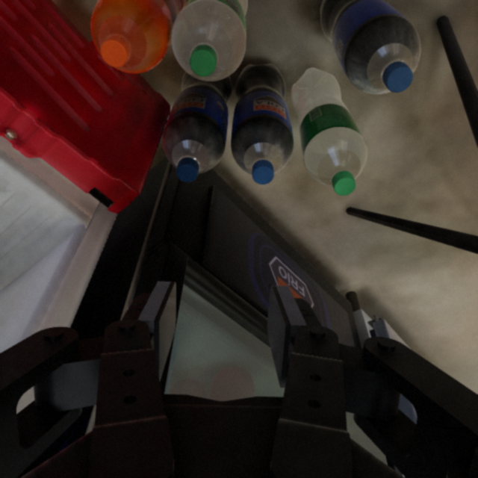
[request] fingertips to the cola bottle seen at [373, 39], full move in tool frame pls
Give it in inches.
[reply] right: 6.9 / up: 6.9 / forward: 14.4
[request] how far is the large cola bottle seen at [196, 119] off the gripper centerline, left or right (inches)?
[reply] left: 1.5
[request] Tell me how to nudge the arm so it's aiming right at the spot at [139, 20]. Give it in inches.
[reply] left: 3.8 / up: 7.6
[request] How far to the left or right of where the gripper is pointing is the spot at [94, 137] (inches)?
[reply] left: 6.4
[request] Robot, how far forward along the tool axis is the large cola bottle seen at [196, 119] from your fingertips (inches)? Leave out the unit.
[reply] 17.3
[request] How far across, left or right, is the spot at [66, 99] from the jaws (inches)?
[reply] left: 7.7
[request] Using the camera on my hand, how far up or down is the large cola bottle seen at [196, 119] from where I point (inches)?
[reply] up: 3.4
[request] Tell me how much farther the gripper must advance to line up with the spot at [66, 99]. Give it in inches. Leave out the unit.
[reply] 15.2
